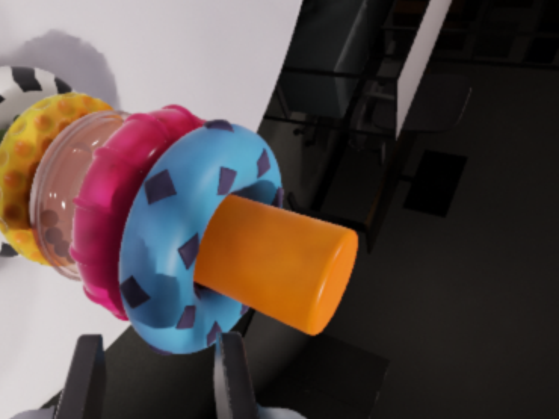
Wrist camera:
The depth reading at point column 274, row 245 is 6.0 inches.
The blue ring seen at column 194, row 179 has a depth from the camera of 5.6 inches.
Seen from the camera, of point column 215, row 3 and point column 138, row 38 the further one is point column 215, row 3.
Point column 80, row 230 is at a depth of 5.7 inches.
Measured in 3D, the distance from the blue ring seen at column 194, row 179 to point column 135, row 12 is 8.3 inches.
